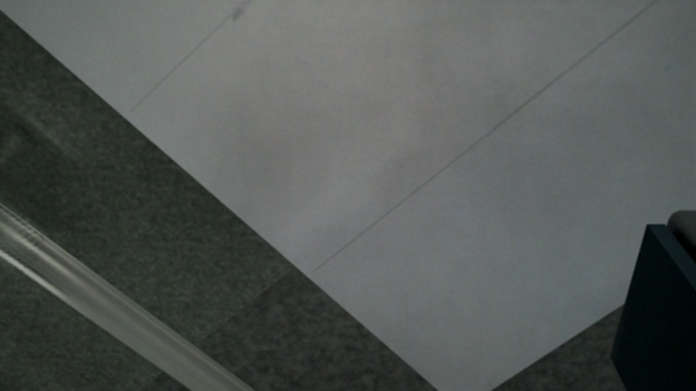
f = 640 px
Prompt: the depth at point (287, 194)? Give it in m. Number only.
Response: 0.248

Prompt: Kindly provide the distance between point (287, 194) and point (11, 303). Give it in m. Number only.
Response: 0.898

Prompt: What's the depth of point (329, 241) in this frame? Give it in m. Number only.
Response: 0.259

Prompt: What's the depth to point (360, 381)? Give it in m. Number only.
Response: 1.095

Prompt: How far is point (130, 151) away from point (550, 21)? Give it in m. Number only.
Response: 0.751

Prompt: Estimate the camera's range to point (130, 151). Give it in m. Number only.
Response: 0.878

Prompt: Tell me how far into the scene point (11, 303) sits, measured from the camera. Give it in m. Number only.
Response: 0.982

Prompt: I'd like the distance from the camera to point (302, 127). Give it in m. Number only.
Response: 0.235

